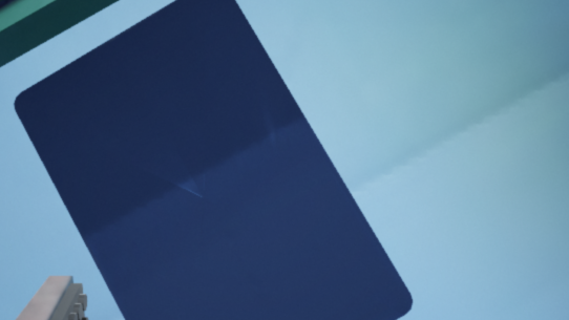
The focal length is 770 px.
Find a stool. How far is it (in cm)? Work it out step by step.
Position in the image: (219, 248)
Edge pixels: (99, 271), (319, 141)
Span in pixels = √((319 − 99)² + (271 − 141)²) = 256 px
Physical span ≈ 21.4 cm
Distance = focal length × physical span / span in pixels = 770 × 21.4 / 256 = 64.4 cm
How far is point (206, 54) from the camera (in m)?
0.659
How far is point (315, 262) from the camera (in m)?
0.627
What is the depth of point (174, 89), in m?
0.659
